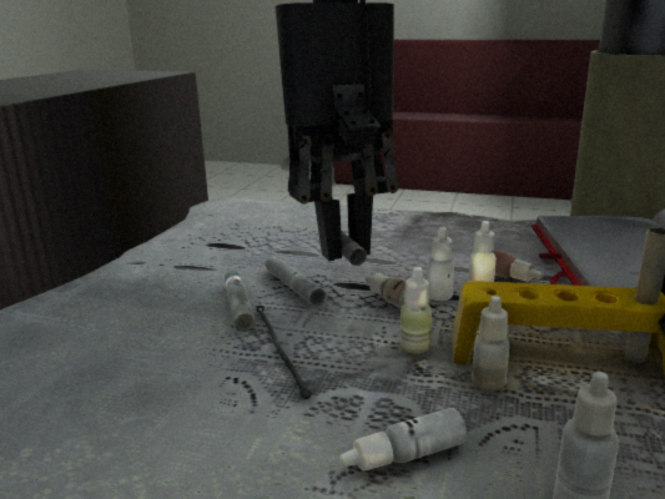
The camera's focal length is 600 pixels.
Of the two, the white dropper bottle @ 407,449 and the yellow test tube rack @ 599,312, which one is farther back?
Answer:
The yellow test tube rack
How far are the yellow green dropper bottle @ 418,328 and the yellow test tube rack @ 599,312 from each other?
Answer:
About 128 mm
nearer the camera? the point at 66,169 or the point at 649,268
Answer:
The point at 649,268
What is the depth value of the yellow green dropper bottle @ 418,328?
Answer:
About 447 mm
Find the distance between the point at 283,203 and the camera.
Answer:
About 831 mm
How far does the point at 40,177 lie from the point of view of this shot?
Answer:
About 1314 mm
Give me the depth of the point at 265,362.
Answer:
About 453 mm
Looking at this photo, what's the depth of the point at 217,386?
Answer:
About 426 mm
